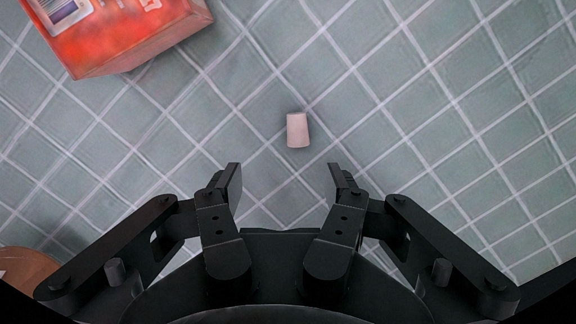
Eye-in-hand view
Question: Would you say the small cork at [297, 122] is behind point [187, 223], depth-wise, from the camera's view? Return a boolean.
Answer: True

Question: Is the camera closer to point [453, 136] than to point [118, 293]? Return a boolean.
Answer: False

Question: Check which of point [552, 114] and point [419, 214] is farther from the camera.
Answer: point [552, 114]

